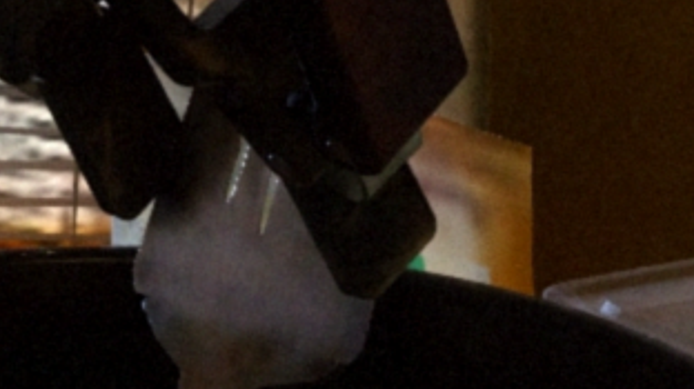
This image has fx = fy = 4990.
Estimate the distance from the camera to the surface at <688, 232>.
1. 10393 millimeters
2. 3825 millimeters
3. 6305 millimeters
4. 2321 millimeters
4
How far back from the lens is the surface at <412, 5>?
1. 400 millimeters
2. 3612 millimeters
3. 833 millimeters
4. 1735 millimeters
3
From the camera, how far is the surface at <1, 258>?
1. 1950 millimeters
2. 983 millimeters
2
